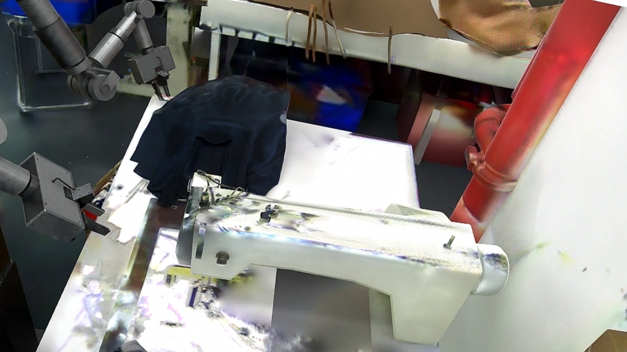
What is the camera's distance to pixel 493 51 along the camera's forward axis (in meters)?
3.029

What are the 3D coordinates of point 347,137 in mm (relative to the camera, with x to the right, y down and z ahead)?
(127, -143, 1974)

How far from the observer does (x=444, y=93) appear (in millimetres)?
3195

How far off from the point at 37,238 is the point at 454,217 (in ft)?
6.384

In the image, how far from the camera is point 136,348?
120.1 cm

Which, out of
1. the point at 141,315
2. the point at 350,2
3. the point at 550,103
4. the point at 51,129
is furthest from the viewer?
the point at 51,129

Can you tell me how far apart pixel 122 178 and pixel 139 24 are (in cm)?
53.4

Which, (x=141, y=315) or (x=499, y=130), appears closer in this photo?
(x=141, y=315)

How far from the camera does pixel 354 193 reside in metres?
1.755

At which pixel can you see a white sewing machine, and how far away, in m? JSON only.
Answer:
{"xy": [445, 274], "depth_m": 1.191}

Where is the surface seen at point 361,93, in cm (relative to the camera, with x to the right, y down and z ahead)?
(30.6, -52.3, 336.8)

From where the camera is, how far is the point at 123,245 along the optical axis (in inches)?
55.88

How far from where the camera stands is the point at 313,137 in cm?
193.6

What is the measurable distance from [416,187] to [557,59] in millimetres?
598

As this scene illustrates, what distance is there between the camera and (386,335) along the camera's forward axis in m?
1.376

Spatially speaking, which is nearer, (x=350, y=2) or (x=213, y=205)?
(x=213, y=205)

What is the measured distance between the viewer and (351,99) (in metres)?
3.419

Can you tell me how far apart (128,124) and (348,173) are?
1.966 m
